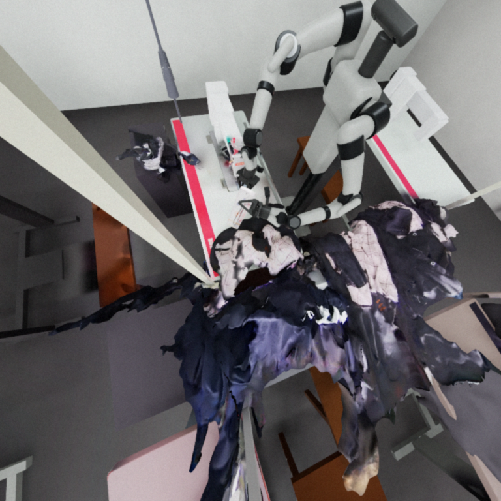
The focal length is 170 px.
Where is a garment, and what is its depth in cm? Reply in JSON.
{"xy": [230, 258], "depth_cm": 87.8}
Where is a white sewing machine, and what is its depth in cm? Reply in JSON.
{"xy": [224, 116], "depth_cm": 92.9}
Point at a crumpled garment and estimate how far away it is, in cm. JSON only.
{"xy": [393, 285], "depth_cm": 81.3}
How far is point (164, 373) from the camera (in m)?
0.899
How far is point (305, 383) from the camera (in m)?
1.429
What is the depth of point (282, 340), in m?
0.722
